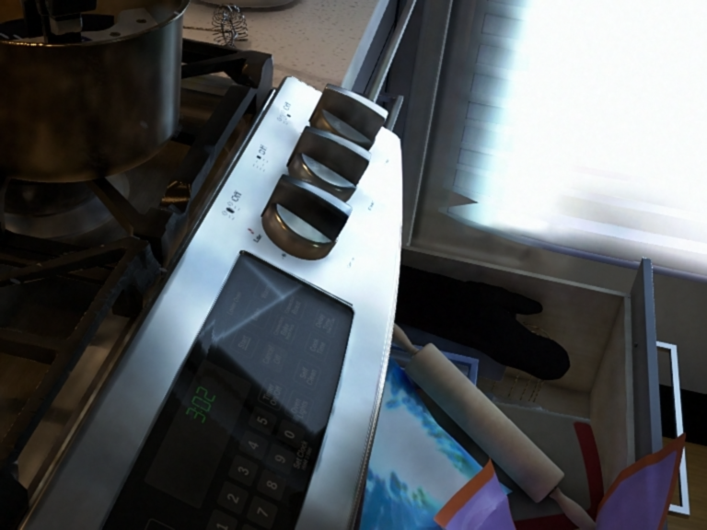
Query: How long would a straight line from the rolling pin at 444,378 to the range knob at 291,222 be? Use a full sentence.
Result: The rolling pin at 444,378 and the range knob at 291,222 sit about 0.8 metres from each other.
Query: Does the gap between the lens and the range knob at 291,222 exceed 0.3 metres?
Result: yes
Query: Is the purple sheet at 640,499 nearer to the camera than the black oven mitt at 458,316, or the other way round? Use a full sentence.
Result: Looking at the black oven mitt at 458,316 and the purple sheet at 640,499, the camera sits closer to the purple sheet.
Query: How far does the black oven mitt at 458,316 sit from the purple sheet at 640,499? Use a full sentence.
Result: The purple sheet at 640,499 and the black oven mitt at 458,316 are 0.4 metres apart.
